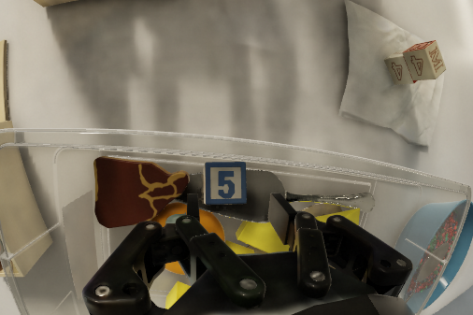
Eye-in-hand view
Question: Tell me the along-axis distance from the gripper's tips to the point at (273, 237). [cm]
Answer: 1.6 cm.

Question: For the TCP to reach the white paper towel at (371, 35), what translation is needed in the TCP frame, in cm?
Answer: 15.2 cm to the right, 16.0 cm up, 4.2 cm forward.

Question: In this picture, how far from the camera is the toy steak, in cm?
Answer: 18.6 cm.

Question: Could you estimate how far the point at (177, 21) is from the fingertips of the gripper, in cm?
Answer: 15.8 cm.

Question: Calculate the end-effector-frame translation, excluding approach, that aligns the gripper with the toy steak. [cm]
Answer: 7.4 cm to the left, 0.4 cm up.

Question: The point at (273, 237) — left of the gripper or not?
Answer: No.

